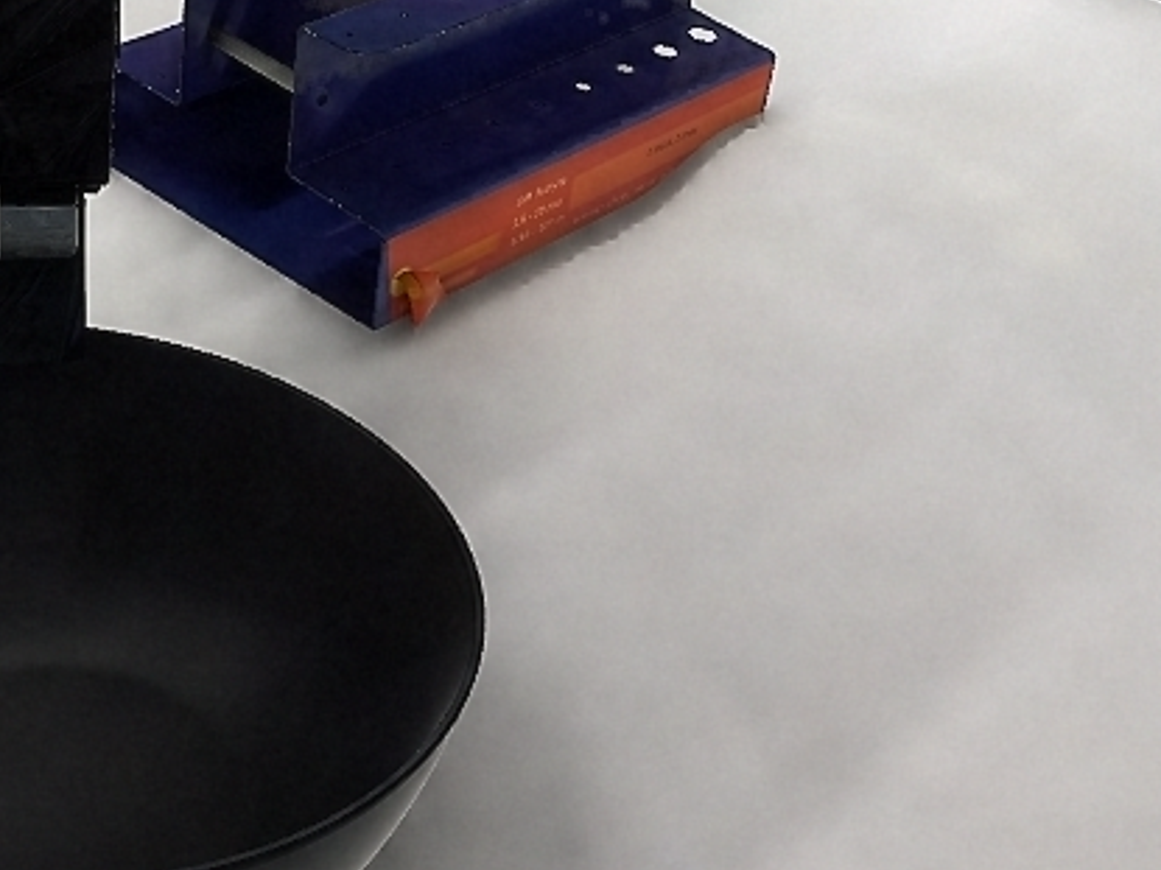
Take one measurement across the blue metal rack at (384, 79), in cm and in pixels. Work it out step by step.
Physical span ≈ 20.2 cm
Edges: (118, 170), (690, 3)
Apparent span = √((690 - 118)² + (170 - 3)²) = 596 px
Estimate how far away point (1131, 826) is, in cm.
52.2
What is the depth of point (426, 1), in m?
0.64
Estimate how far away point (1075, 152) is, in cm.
80.0
